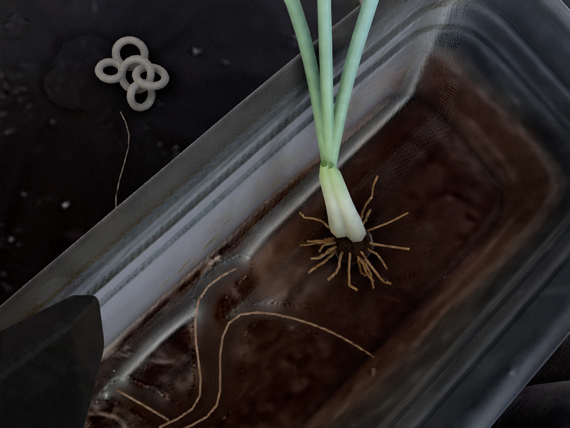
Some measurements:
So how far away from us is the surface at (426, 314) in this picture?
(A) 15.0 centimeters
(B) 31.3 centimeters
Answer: B
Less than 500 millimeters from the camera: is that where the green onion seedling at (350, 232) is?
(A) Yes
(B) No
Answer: A
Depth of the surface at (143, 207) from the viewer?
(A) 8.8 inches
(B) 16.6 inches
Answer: A
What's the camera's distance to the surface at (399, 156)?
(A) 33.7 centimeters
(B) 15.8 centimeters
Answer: A
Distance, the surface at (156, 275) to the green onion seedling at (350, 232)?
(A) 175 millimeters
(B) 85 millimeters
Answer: B
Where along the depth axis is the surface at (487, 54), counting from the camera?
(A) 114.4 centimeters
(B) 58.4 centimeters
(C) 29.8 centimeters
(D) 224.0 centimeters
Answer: C
